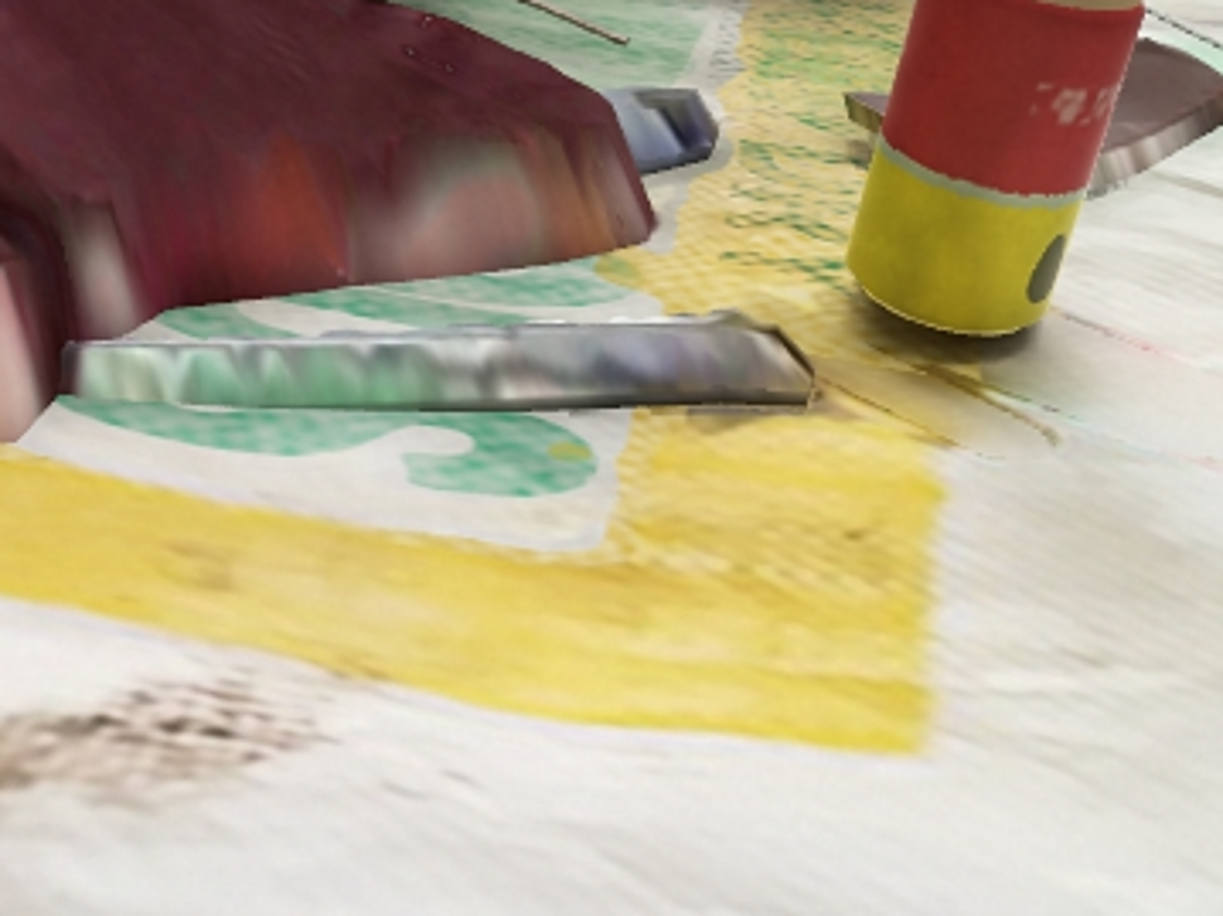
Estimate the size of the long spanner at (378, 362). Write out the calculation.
Actual size: about 11.9 cm
Opposite edges: (61, 367), (806, 356)
Size in the image = sqrt((806 - 61)^2 + (367 - 356)^2) = 745 px
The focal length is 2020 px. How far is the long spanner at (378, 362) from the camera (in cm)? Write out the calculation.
Distance from the camera = focal length * actual size / size in the image = 2020 * 11.9 / 745 = 32.3 cm
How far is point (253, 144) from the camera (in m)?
0.353
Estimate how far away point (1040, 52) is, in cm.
32.2
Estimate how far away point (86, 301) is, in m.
0.320
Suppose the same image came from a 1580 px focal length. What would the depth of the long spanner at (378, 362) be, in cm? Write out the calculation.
Distance from the camera = focal length * actual size / size in the image = 1580 * 11.9 / 745 = 25.2 cm
